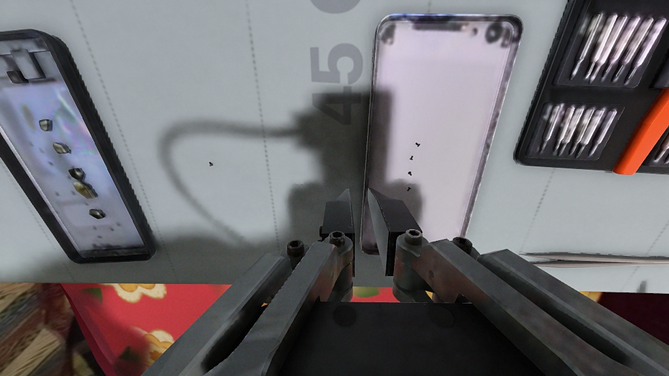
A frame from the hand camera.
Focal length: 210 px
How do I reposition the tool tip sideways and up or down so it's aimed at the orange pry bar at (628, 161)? 167 mm right, 19 mm up
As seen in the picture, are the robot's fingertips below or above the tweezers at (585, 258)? above
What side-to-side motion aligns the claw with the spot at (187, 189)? 125 mm left
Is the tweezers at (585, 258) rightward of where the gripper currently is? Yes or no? yes
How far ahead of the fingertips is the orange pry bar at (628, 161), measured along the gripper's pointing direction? about 8 mm
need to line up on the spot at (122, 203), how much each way 176 mm left, 18 mm down
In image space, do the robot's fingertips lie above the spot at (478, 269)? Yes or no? yes
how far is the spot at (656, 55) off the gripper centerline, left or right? 160 mm right
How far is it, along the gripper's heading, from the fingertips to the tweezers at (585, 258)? about 12 mm
